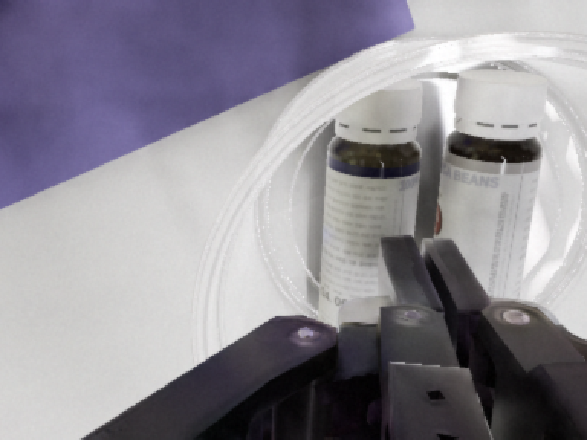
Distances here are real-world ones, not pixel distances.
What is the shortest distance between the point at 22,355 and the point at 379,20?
0.149 meters

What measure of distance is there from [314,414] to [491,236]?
0.087 metres

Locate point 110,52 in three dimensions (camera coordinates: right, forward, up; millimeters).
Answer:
(-49, 194, 45)

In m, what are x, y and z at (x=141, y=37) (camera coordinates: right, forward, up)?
(-0.040, 0.193, 0.048)

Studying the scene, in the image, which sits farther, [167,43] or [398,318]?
[167,43]

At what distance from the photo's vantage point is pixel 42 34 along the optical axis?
0.193 m

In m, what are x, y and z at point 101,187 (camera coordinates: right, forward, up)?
(-0.055, 0.209, 0.009)

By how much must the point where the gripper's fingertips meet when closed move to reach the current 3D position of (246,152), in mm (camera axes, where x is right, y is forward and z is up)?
(-40, 34, 32)

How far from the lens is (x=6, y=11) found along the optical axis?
0.190 meters

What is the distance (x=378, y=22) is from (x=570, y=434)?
0.126 m

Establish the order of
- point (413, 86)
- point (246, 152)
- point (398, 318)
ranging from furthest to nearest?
1. point (246, 152)
2. point (413, 86)
3. point (398, 318)

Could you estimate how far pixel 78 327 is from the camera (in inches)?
8.88

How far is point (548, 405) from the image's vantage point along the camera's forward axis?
0.099 meters

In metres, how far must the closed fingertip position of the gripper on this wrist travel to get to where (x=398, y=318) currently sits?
0.049

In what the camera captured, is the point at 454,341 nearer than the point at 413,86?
Yes

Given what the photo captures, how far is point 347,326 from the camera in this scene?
0.133 metres

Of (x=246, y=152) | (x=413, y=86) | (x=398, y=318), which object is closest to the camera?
(x=398, y=318)

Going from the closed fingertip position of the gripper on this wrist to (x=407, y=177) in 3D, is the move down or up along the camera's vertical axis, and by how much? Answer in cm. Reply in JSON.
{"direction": "up", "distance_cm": 2.4}

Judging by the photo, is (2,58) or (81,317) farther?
(81,317)

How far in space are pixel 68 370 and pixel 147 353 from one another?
27 millimetres

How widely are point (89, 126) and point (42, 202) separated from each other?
0.028 meters

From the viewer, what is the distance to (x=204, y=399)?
102 mm

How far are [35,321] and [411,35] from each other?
14.0 cm

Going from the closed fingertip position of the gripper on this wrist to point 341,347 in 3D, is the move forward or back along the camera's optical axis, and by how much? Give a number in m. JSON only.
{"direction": "back", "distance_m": 0.045}

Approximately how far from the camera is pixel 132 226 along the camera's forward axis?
0.214 m

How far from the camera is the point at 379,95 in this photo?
0.576ft

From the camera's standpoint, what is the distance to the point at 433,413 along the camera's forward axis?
0.092 meters
